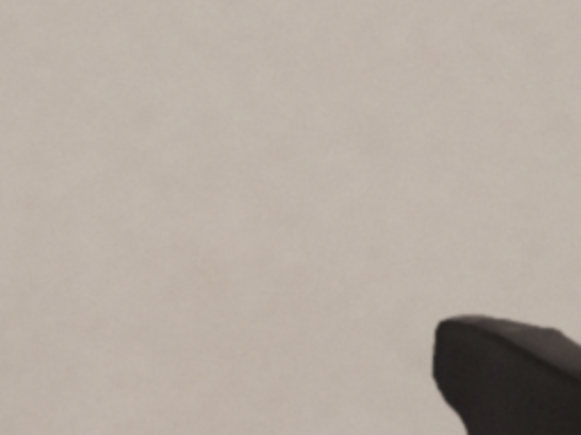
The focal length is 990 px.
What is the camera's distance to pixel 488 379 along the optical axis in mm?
111

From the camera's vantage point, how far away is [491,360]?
0.362 ft

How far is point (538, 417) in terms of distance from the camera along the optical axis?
3.94 inches

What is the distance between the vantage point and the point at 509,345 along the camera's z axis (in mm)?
107

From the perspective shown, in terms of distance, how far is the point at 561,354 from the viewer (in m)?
0.100

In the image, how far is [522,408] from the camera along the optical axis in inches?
4.07
